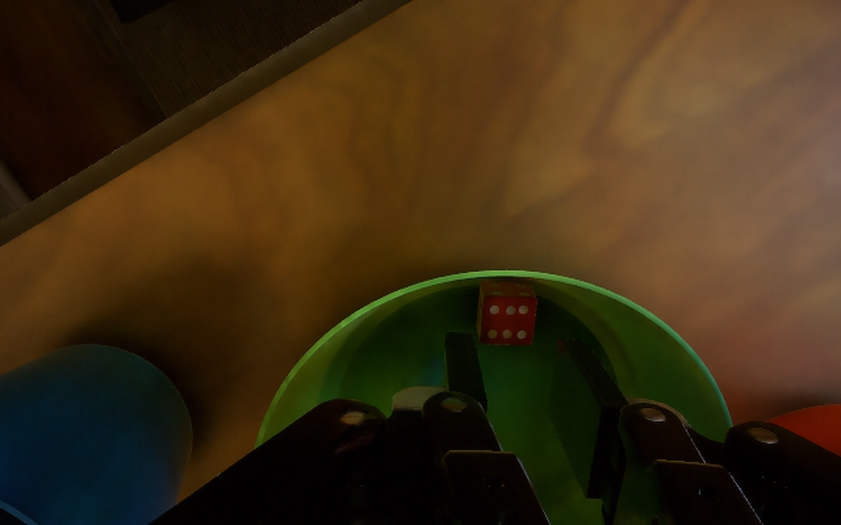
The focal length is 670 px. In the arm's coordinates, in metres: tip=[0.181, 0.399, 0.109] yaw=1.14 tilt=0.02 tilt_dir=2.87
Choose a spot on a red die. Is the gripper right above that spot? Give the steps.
Red die: at (507, 305)
Going straight down, the gripper lands at: (495, 328)
Error right in the picture ≈ 0.001 m
Error up in the picture ≈ 0.013 m
Picture right, in the arm's axes = (cos(yaw), sin(yaw)) = (cos(1.14), sin(1.14)) = (0.418, 0.909)
Picture up, in the arm's axes = (-sin(yaw), cos(yaw)) = (-0.909, 0.418)
Move = error right × picture right + error up × picture up = 0.001 × (0.418, 0.909) + 0.013 × (-0.909, 0.418) = (-0.011, 0.006) m
Goal = tip + move = (0.181, 0.399) + (-0.011, 0.006) = (0.170, 0.405) m
Length of the move = √((-0.011)² + 0.006²) = 0.013 m
Lined up (within 0.02 m)? 0.013 < 0.02, so yes
